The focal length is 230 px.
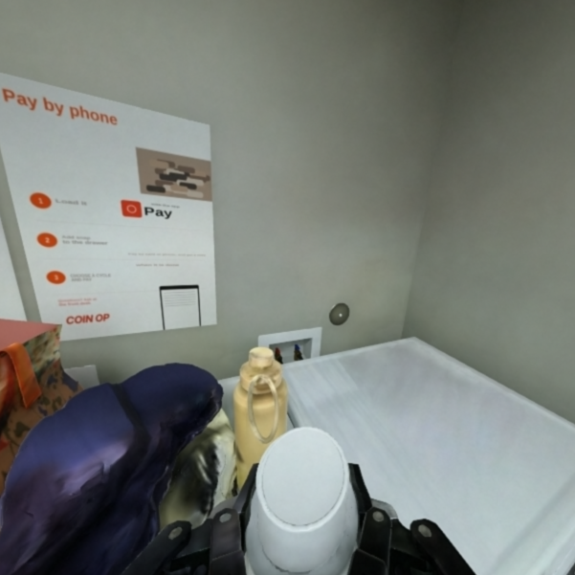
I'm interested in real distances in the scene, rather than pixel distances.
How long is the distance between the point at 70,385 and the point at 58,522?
292mm

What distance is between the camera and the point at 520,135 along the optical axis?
25.12 inches

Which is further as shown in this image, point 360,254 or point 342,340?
point 342,340

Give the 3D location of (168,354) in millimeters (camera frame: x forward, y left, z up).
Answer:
(815, 359, -222)

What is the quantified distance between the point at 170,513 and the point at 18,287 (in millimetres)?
658

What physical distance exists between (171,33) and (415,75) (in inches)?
32.83

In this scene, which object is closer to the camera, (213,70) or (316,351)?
(213,70)

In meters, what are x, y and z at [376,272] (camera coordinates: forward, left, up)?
(0.992, -0.444, 0.069)

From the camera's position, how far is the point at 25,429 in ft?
1.231

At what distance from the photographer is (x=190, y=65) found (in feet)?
2.081

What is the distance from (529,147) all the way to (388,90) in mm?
523

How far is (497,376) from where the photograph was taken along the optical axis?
735 millimetres

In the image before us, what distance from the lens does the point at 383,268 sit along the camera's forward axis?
998 millimetres

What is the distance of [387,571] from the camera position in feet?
0.253

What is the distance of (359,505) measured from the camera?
108mm

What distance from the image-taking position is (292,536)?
90 millimetres

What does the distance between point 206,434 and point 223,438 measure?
34 millimetres

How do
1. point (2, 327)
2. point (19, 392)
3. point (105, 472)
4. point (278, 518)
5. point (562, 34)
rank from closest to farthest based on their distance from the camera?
1. point (278, 518)
2. point (105, 472)
3. point (19, 392)
4. point (2, 327)
5. point (562, 34)

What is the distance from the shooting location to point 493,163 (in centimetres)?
71.6

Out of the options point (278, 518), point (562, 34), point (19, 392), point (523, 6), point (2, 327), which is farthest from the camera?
point (523, 6)

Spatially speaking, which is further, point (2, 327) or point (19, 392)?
point (2, 327)

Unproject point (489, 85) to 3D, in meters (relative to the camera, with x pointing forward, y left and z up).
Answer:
(0.717, -0.762, 0.741)

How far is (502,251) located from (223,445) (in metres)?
1.025
